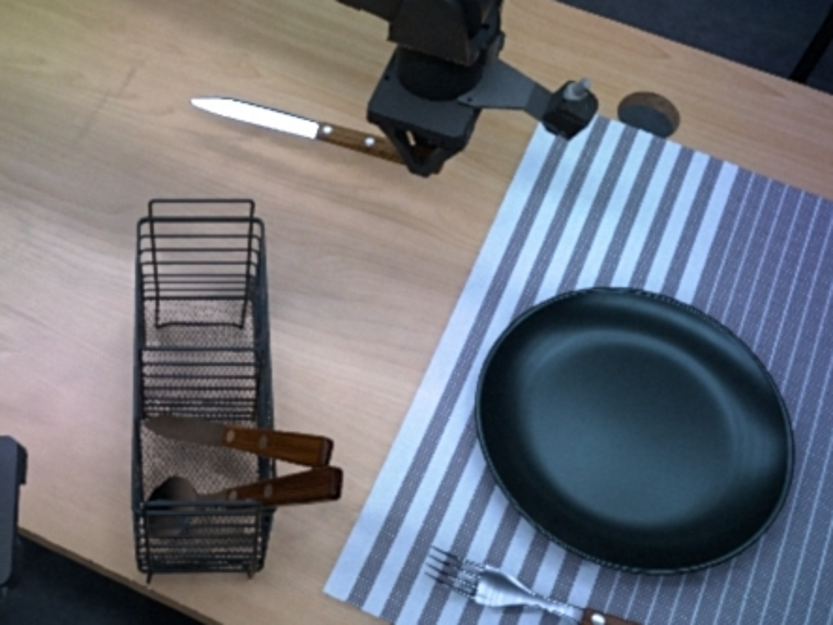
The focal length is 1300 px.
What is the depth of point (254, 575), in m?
0.810
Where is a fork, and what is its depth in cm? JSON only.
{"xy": [498, 594], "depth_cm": 82.4}
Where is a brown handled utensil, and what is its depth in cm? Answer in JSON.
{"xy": [312, 453], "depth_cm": 69.1}
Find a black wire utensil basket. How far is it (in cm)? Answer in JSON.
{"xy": [263, 398], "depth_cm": 79.8}
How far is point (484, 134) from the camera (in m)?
1.021
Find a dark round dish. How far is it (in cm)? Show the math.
Pixel: (606, 479)
Opposite edges: (486, 356), (784, 505)
Span in the image = √((784 - 486)² + (505 - 356)²) = 333 px
True span ≈ 21.2 cm
Distance from the camera = focal length · true span / span in the image = 1300 · 21.2 / 333 = 82.8 cm
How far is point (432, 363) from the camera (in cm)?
91.2
